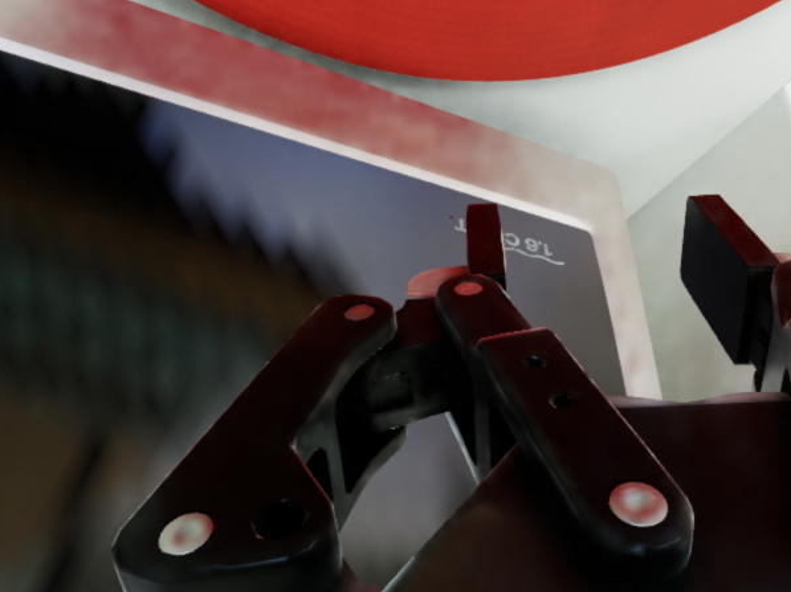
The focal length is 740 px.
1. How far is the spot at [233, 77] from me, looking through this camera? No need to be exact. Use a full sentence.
The photo places the spot at [233, 77] at a depth of 10 inches.
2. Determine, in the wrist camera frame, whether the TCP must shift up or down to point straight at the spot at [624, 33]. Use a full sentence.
To be aimed dead at the spot at [624, 33], I should move in my camera view up.
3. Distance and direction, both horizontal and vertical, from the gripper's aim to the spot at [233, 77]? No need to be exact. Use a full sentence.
The horizontal and vertical correction to target the spot at [233, 77] is 4 inches left and 0 inches up.
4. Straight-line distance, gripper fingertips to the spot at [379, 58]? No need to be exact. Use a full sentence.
The gap between the jaw tips and the spot at [379, 58] is about 7 inches.
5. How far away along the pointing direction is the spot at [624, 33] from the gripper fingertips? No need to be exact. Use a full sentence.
Measured along the approach axis, the fingertips are short of the spot at [624, 33] by 6 inches.
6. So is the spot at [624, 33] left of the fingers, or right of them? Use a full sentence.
In the photo, the spot at [624, 33] is found to the right of the gripper.
